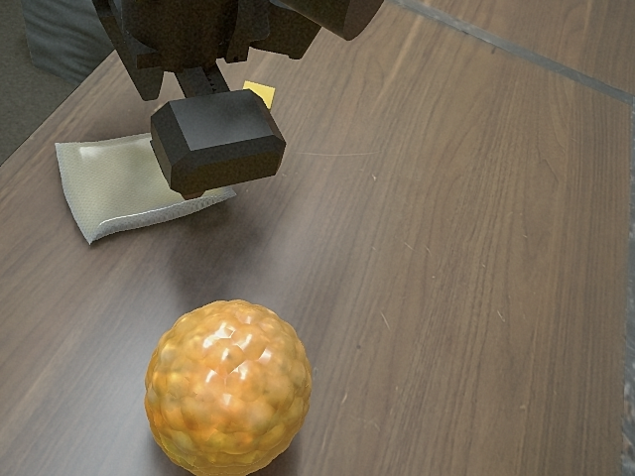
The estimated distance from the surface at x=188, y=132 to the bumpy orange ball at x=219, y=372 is 4.5 inches.
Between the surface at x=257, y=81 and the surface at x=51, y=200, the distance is 7.9 inches.
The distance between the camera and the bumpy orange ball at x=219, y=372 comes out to 10.8 inches.
